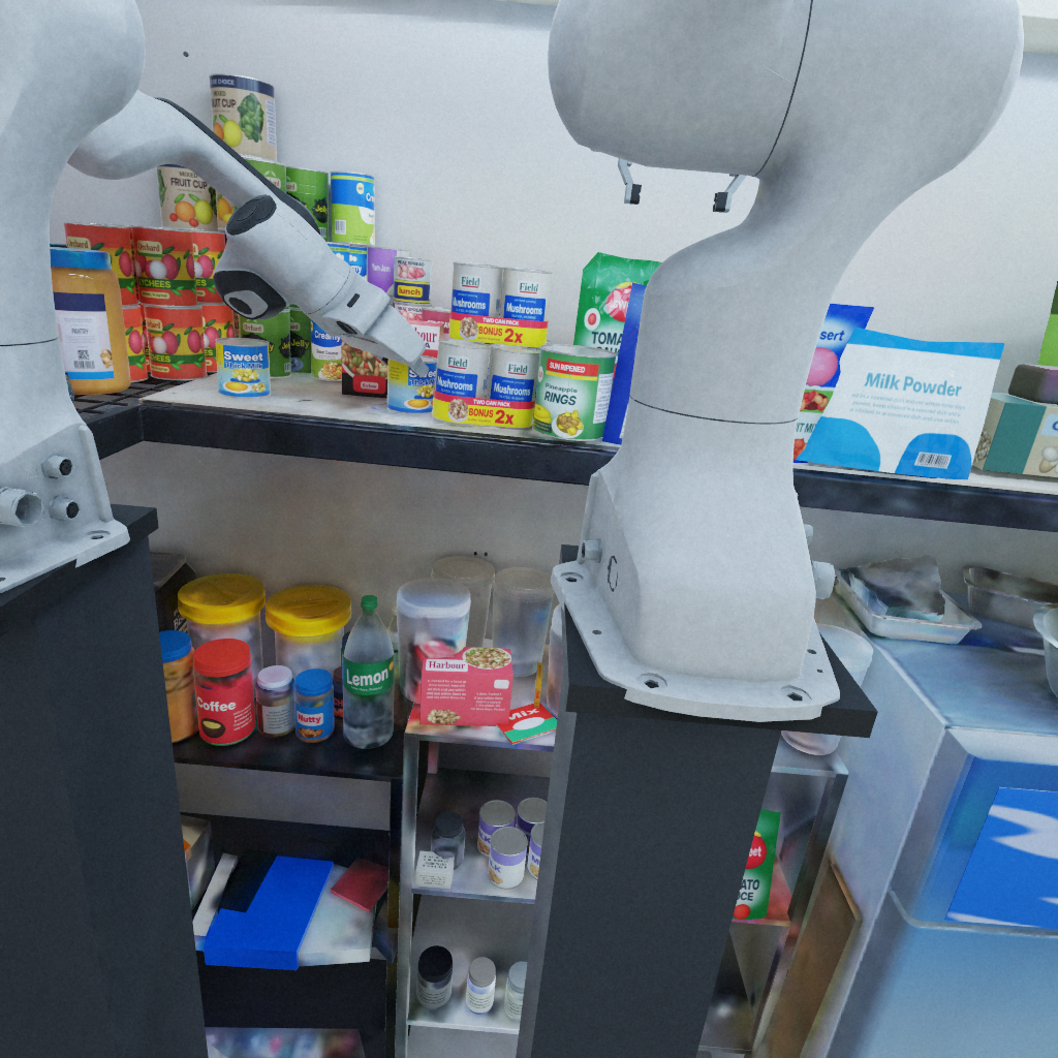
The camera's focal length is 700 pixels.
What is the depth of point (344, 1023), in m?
1.764
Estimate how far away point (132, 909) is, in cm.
61.8
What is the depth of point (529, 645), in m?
1.393
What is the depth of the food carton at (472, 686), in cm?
122.5
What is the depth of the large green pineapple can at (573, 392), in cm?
99.3
